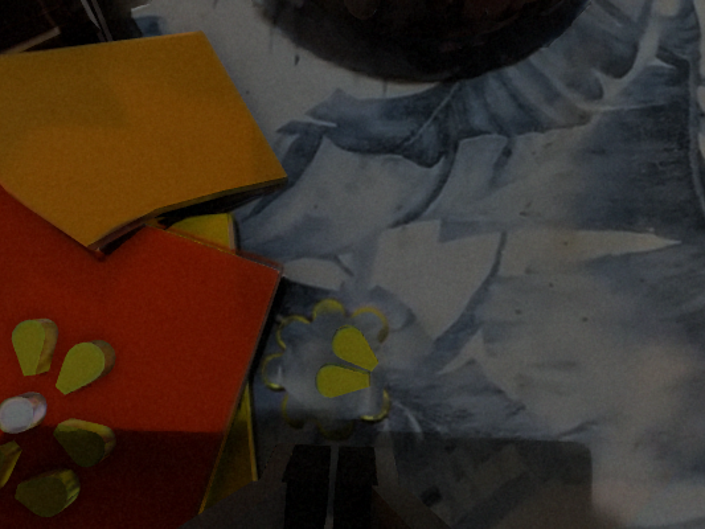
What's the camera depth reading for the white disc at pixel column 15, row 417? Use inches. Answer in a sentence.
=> By my estimate, the white disc at pixel column 15, row 417 is 3.7 inches from the camera.
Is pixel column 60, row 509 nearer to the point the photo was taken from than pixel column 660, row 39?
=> Yes.
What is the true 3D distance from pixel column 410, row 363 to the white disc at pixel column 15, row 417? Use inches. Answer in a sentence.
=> The distance from pixel column 410, row 363 to the white disc at pixel column 15, row 417 is 5.3 inches.
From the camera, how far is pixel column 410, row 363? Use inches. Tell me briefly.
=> Pixel column 410, row 363 is at a depth of 4.3 inches.
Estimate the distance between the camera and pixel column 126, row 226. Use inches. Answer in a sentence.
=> Relative to the camera, pixel column 126, row 226 sits at a depth of 3.8 inches.
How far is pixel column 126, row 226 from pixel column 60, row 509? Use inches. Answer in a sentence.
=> distance from pixel column 126, row 226 to pixel column 60, row 509 is roughly 3.7 inches
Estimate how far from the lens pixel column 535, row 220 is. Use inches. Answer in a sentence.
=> Measured from the camera, pixel column 535, row 220 is 4.4 inches away.
